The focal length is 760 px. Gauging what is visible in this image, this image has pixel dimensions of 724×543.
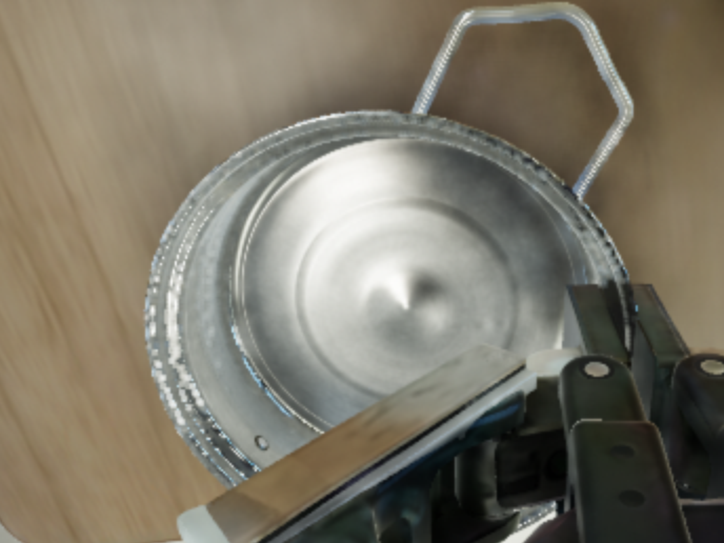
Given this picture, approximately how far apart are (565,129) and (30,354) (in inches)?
5.68

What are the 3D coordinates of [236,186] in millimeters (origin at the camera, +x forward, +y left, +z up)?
(152, 23, 16)

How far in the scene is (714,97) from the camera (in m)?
0.160

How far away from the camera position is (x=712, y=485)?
101mm

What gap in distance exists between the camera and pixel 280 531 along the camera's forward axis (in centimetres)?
8.5

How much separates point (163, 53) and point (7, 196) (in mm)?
52

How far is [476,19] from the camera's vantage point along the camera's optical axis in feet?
0.439

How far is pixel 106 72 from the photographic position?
178 mm

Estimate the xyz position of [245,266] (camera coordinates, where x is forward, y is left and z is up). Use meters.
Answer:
(0.185, 0.026, 0.001)

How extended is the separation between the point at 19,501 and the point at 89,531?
0.020m

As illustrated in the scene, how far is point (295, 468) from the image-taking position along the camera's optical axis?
0.094 metres

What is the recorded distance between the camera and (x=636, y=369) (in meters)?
0.142

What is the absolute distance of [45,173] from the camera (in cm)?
18.8

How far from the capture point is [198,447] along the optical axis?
17.0 cm

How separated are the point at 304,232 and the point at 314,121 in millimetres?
44

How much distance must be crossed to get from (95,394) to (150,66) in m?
0.087

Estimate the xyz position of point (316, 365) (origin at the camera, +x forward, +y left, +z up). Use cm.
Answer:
(19.1, 1.1, -2.3)

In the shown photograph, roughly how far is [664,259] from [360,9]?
8.8 cm
